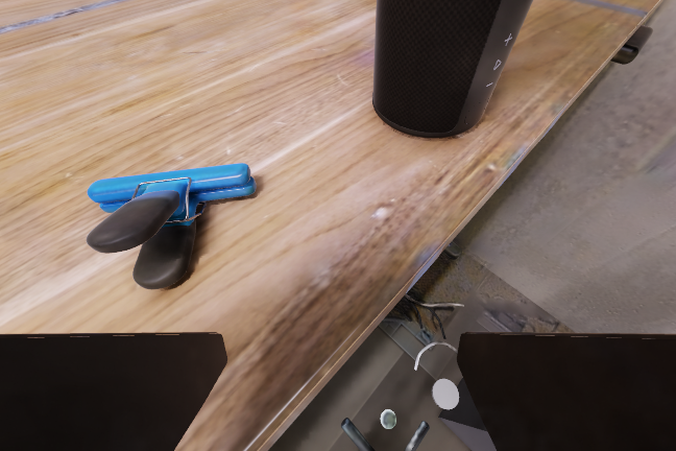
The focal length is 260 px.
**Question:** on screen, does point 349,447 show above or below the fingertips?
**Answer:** Below

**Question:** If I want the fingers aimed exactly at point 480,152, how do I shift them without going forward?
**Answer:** Right: 83 millimeters, up: 51 millimeters

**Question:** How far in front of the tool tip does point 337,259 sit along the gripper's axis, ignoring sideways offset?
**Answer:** 47 millimeters

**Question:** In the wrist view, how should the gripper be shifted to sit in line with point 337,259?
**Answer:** Left: 5 millimeters, up: 6 millimeters

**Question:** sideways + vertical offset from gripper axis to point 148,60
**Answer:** Left: 184 millimeters, up: 124 millimeters

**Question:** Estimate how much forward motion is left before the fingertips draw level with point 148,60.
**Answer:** 205 millimeters

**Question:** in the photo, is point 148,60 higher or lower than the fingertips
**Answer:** Higher

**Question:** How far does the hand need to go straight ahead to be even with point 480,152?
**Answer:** 106 millimeters

